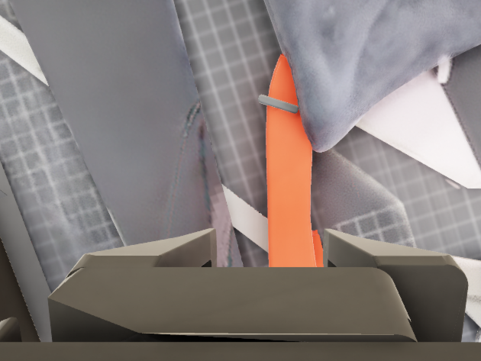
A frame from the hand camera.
I need to point straight at the orange utility knife near <285, 175>. How much left/right, how much up/down? (in millimetres) Return JSON. Count right and down as positive.

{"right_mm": 7, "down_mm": -10}

does point <237, 5> fall within 50 mm of gripper tips
Return JSON.

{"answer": false}

How far must I push the gripper forward so the fingertips line up with the orange utility knife near <285, 175>? (in millimetres) Return JSON.

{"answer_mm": 51}

